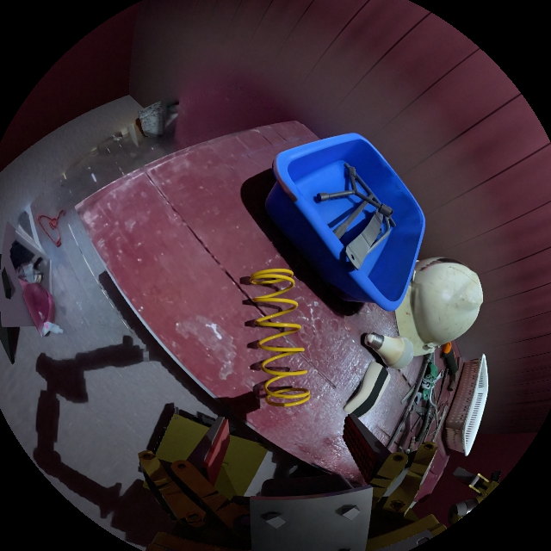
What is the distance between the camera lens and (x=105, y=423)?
0.705 metres

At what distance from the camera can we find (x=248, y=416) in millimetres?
212

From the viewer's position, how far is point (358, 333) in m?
0.316

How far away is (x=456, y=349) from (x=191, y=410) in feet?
4.249

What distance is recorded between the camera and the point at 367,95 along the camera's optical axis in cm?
52.6

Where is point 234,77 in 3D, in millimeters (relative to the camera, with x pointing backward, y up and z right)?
(-743, 1041, -215)

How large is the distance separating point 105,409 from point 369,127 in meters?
1.874

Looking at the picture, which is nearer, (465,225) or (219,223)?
(219,223)

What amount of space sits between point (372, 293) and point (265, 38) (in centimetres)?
112.7

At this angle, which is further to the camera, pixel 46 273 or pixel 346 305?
pixel 46 273

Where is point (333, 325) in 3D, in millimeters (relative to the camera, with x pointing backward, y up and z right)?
(-298, -75, 86)

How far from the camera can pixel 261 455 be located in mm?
781

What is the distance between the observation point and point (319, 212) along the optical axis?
0.347 m

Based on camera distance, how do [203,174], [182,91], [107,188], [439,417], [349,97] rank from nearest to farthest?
[107,188] < [203,174] < [439,417] < [349,97] < [182,91]

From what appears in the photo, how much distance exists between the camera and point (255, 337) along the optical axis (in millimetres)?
245

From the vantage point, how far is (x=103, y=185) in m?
1.048

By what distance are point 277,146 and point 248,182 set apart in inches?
5.16
